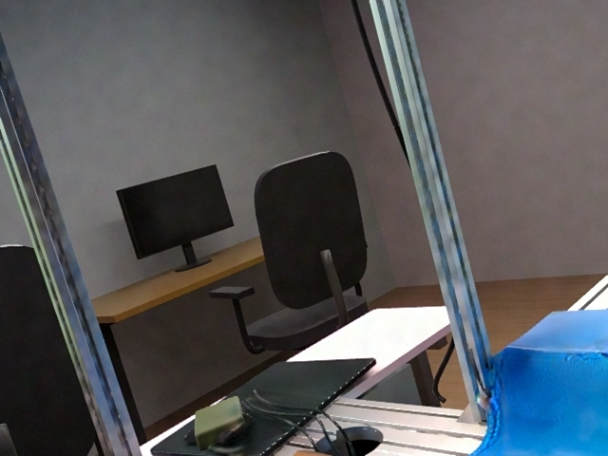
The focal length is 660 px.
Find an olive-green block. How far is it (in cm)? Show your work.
Pixel: (218, 418)
Endpoints: (185, 436), (245, 413)
Size in pixels = sqrt((245 - 185)^2 + (436 - 413)^2) = 64 px
Physical size: about 9.7 cm
Distance = focal length * physical size / size in pixels = 660 * 9.7 / 64 = 100.0 cm
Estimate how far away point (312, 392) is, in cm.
106.9
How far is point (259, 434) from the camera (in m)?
0.961
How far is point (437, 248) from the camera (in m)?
0.799
